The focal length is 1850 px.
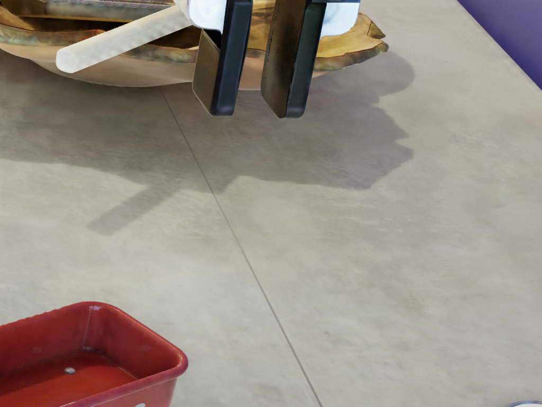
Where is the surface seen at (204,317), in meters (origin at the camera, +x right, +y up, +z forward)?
(-0.025, -0.043, 0.707)

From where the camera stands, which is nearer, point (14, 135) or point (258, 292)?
point (258, 292)

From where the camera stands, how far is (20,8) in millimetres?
899

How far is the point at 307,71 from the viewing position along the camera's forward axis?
0.55m

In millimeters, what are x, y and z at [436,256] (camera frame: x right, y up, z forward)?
(71, -23, 794)

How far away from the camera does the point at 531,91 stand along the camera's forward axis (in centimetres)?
100.3

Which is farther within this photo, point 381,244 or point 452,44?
point 452,44

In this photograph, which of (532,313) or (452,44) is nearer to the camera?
(532,313)

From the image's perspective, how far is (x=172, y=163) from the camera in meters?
0.83

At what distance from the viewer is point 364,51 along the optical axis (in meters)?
0.86

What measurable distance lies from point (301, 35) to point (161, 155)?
0.30 m

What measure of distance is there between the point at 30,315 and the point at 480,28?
475mm

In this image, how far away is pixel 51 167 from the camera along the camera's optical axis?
0.80 metres

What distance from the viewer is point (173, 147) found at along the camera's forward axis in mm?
846

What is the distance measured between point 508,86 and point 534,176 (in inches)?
4.72

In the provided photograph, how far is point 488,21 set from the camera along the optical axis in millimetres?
1092

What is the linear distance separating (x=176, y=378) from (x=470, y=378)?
0.514 feet
